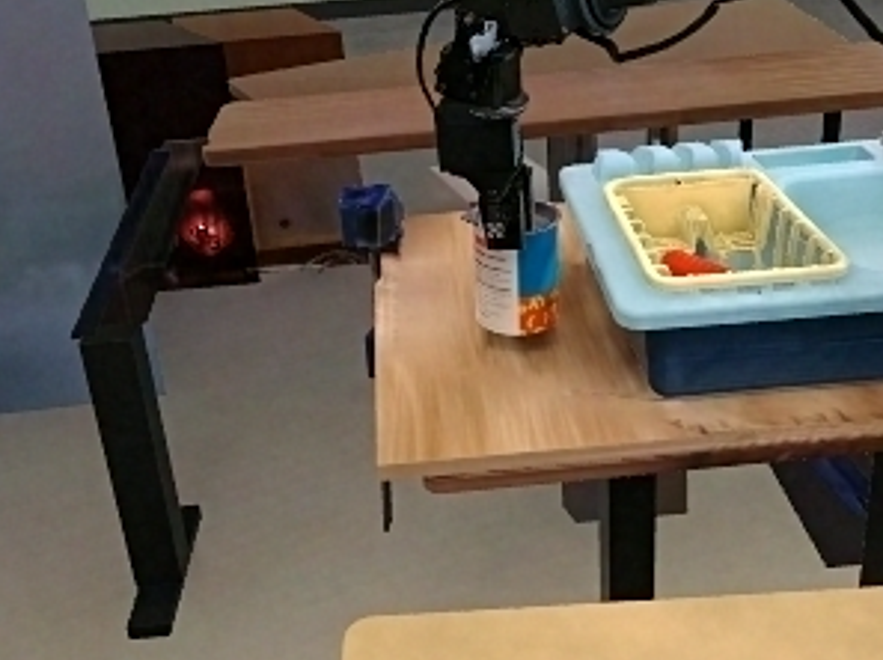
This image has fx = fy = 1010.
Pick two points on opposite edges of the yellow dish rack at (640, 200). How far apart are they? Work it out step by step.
True size: about 13.4 cm
Edge pixels: (621, 236), (811, 221)
Size in the image = sqrt((811 - 621)^2 + (236 - 221)^2) = 191 px
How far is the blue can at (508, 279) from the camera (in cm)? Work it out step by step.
True size: about 5.9 cm
Edge pixels: (475, 279), (558, 279)
Size in the image = 558 - 475 = 83 px
Depth = focal length * true size / size in the image = 1010 * 5.9 / 83 = 71.8 cm
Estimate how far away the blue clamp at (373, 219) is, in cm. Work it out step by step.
True size: about 8.0 cm
Edge pixels: (370, 187), (379, 279)
Size in the image = sqrt((379 - 370)^2 + (279 - 187)^2) = 92 px
Depth = focal length * true size / size in the image = 1010 * 8.0 / 92 = 87.8 cm
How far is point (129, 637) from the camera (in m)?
1.441
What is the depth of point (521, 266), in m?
0.706
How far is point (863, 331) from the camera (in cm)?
65.7
